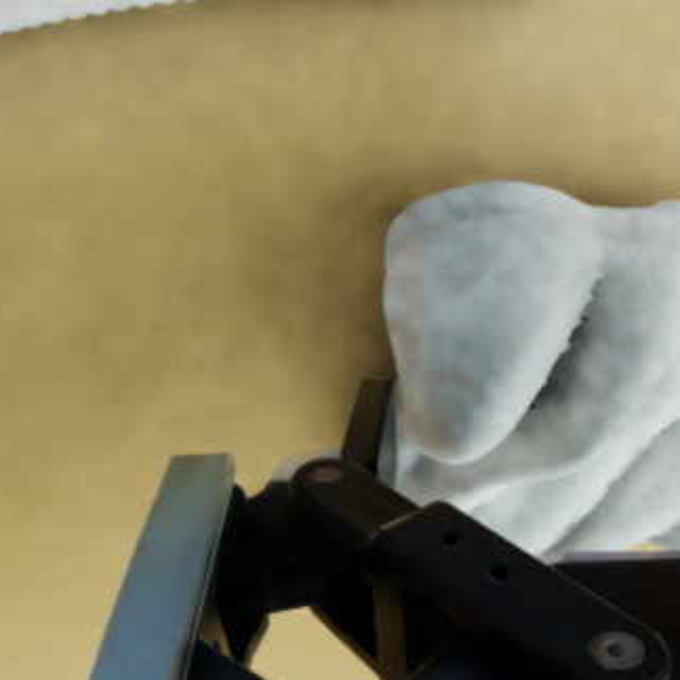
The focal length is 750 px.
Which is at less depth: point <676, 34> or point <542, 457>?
Point <542, 457>

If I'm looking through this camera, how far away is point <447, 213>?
0.17 meters

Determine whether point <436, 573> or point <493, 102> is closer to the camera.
Point <436, 573>

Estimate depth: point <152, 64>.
0.19 meters

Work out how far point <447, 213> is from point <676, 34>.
0.10 meters

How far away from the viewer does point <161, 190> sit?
0.20 meters

